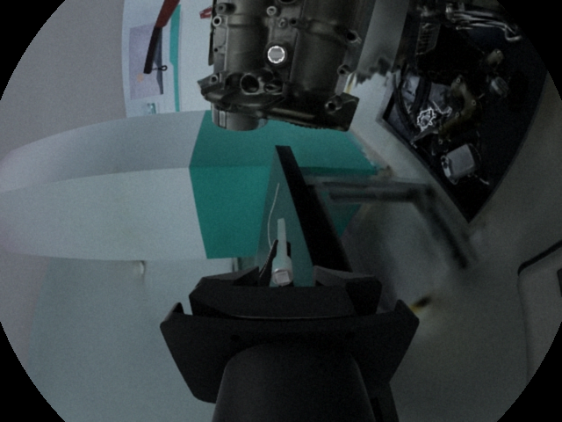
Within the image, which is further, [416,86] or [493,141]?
[416,86]

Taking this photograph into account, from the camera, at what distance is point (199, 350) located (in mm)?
64

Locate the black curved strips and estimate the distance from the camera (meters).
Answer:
[399,88], 0.715 meters

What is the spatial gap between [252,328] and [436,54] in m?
0.907

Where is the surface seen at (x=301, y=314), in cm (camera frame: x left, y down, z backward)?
(-0.8, 3.9, -7.1)

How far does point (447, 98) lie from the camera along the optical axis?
0.511 m

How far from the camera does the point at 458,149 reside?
0.474 metres

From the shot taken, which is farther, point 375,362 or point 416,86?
point 416,86

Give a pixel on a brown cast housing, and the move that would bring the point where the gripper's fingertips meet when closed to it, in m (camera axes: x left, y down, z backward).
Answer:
(458, 126), offset (-0.591, -0.335, -0.307)

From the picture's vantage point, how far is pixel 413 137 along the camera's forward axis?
0.721 metres

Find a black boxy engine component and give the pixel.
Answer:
(447, 63)

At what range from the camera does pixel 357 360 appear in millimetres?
65

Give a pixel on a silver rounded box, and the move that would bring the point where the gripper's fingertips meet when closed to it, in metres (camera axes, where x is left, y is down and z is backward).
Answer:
[464, 170], offset (-0.571, -0.177, -0.295)

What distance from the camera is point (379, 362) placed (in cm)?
6.6

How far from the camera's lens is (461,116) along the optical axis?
0.445 metres

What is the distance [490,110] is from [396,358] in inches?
30.36

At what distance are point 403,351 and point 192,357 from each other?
89 mm

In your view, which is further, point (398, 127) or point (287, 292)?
point (398, 127)

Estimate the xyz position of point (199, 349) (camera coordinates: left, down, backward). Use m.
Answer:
(0.031, 0.053, -0.063)

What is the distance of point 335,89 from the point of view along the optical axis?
20.5 centimetres

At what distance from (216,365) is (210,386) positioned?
22 millimetres
